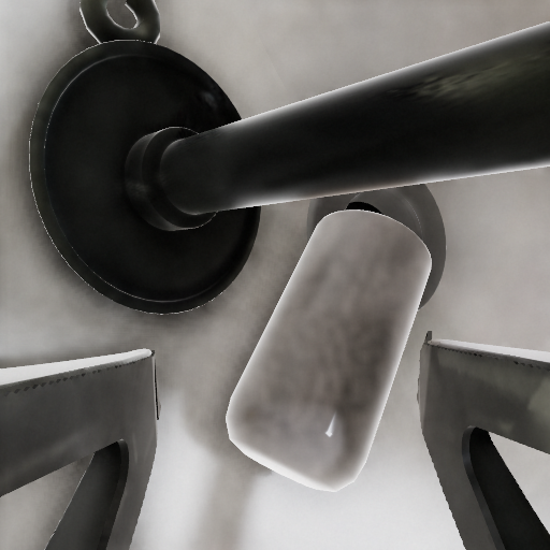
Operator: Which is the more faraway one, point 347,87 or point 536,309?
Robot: Point 536,309
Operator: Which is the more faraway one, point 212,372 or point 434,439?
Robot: Point 212,372
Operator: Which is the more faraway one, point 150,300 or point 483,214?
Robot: Point 483,214
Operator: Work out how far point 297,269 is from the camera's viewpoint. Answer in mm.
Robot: Roughly 99 mm
